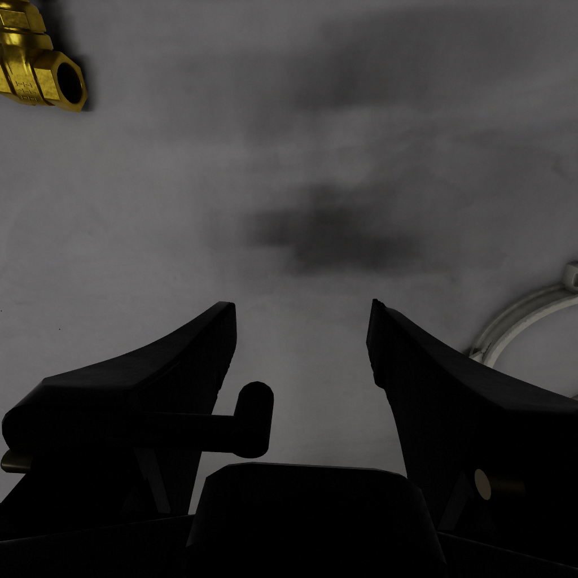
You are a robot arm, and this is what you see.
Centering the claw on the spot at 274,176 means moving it 0.019 meters left and 0.051 meters up.
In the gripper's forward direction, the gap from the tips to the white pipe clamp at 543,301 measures 0.072 meters.
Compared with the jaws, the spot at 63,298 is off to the left.
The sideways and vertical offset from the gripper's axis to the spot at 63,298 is 0.178 meters left and 0.034 meters down.
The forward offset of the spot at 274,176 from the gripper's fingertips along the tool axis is 0.082 meters.
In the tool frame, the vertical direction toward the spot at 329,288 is down.
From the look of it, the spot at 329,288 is 0.202 meters from the camera.
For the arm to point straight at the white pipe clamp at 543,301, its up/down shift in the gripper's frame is 0.025 meters down.
